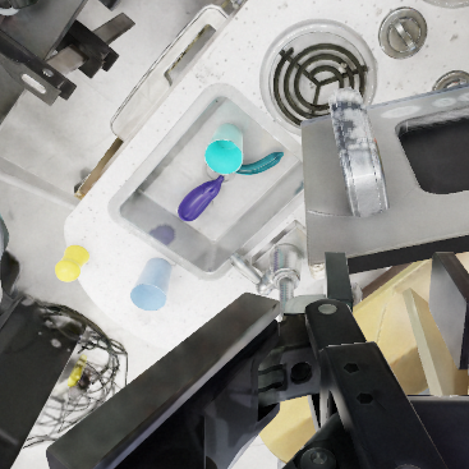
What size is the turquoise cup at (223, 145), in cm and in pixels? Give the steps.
True span: about 6.9 cm
Endpoints: (223, 124), (223, 175)
Span in pixels = 175 - 124 = 51 px
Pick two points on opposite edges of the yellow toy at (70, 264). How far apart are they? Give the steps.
True span: about 5.5 cm
Endpoints: (61, 280), (82, 246)
Span in pixels = sqrt((82 - 61)^2 + (280 - 246)^2) = 40 px
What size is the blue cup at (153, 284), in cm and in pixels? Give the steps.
True span: about 7.4 cm
Endpoints: (142, 308), (166, 260)
Span in pixels = sqrt((166 - 142)^2 + (308 - 260)^2) = 54 px
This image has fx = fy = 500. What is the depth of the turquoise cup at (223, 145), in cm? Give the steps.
Distance from the camera = focal length * true span / span in pixels = 500 * 6.9 / 51 = 67.6 cm
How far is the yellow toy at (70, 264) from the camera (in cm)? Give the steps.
Distance from the camera = focal length * true span / span in pixels = 500 * 5.5 / 40 = 68.8 cm
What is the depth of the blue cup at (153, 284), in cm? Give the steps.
Distance from the camera = focal length * true span / span in pixels = 500 * 7.4 / 54 = 68.5 cm
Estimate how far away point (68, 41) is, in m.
0.451
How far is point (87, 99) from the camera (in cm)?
113.8
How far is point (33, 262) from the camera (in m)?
1.399
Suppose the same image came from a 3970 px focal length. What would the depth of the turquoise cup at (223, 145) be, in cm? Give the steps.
Distance from the camera = focal length * true span / span in pixels = 3970 * 6.9 / 51 = 537.1 cm
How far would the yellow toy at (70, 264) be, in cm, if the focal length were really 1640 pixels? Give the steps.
Distance from the camera = focal length * true span / span in pixels = 1640 * 5.5 / 40 = 225.5 cm
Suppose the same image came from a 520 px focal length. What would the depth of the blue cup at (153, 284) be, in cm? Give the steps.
Distance from the camera = focal length * true span / span in pixels = 520 * 7.4 / 54 = 71.3 cm
